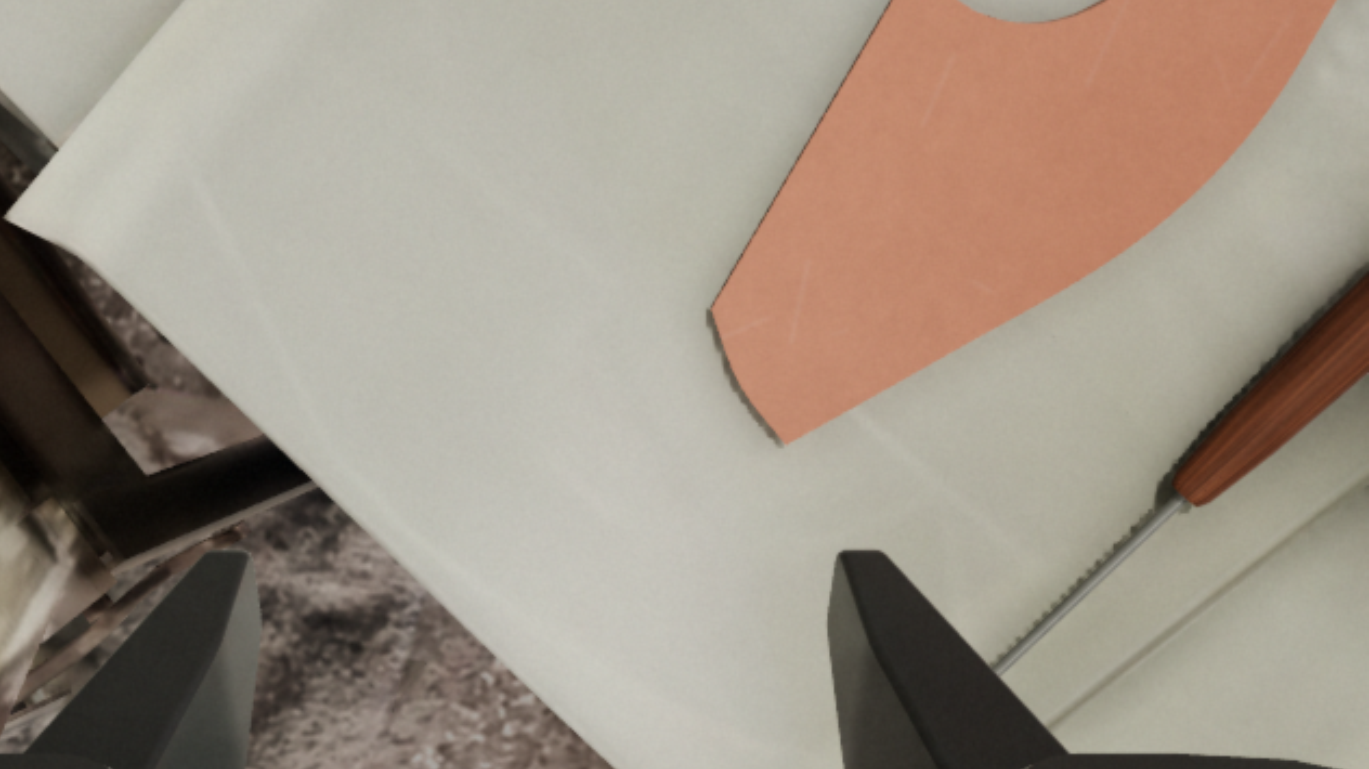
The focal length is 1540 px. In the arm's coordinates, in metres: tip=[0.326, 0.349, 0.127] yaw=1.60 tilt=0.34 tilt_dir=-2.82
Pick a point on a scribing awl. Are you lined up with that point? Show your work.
Scribing awl: at (1207, 471)
Where the gripper would land: (616, 258)
Gap right in the image ≈ 0.101 m
Gap up in the image ≈ -0.033 m
Image right, in the arm's axes = (cos(yaw), sin(yaw)) = (cos(1.60), sin(1.60)) = (-0.029, 1.000)
Image up, in the arm's axes = (-sin(yaw), cos(yaw)) = (-1.000, -0.029)
Move = gap right × image right + gap up × image up = 0.101 × (-0.029, 1.000) + (-0.033) × (-1.000, -0.029) = (0.030, 0.102) m
New position = tip + move = (0.326, 0.349) + (0.030, 0.102) = (0.356, 0.451) m
Length of the move = √(0.030² + 0.102²) = 0.106 m
Lined up (within 0.02 m)? 0.106 ≥ 0.02, so no
